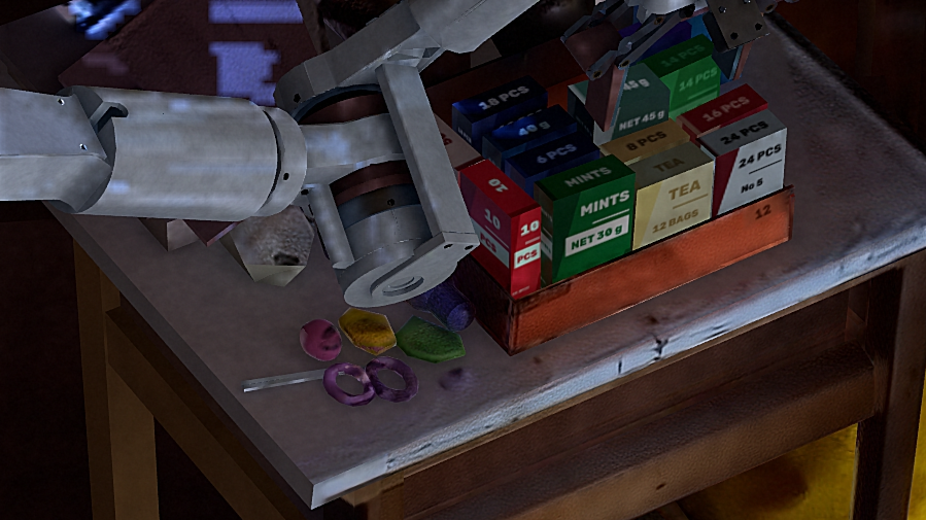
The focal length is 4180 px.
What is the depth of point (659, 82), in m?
2.51
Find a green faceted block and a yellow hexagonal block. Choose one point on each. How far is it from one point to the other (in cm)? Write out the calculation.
Green faceted block: at (421, 333), depth ≈ 248.6 cm
Yellow hexagonal block: at (365, 330), depth ≈ 248.1 cm
Difference across the image ≈ 3.4 cm
Depth difference = 248.6 − 248.1 = 0.5 cm
Total distance = √(difference across the image² + depth difference²) = √(3.4² + 0.5²) = 3.4 cm
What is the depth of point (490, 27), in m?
2.24
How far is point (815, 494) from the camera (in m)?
3.24
